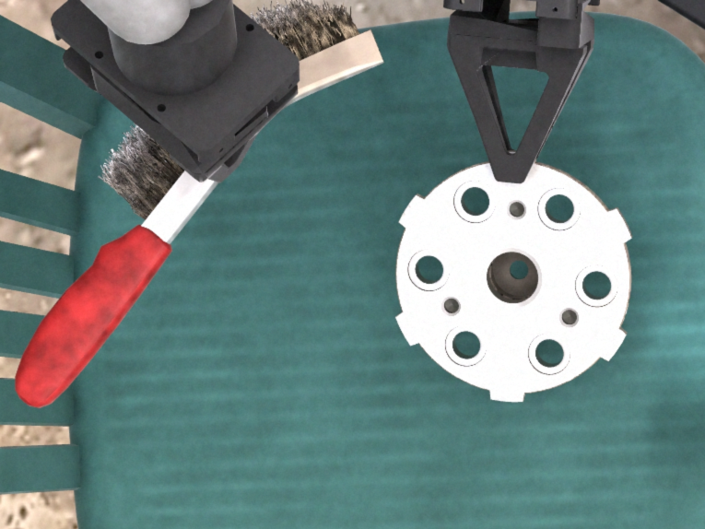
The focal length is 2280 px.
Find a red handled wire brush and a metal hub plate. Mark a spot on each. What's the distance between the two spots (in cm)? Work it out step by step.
Red handled wire brush: pixel (119, 289), depth ≈ 112.4 cm
Metal hub plate: pixel (537, 316), depth ≈ 116.3 cm
Difference across the image ≈ 20.8 cm
Depth difference = 116.3 − 112.4 = 3.9 cm
Total distance = √(difference across the image² + depth difference²) = √(20.8² + 3.9²) = 21.2 cm
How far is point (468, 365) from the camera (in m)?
1.175
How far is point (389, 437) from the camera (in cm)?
124.5
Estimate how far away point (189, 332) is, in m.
1.274
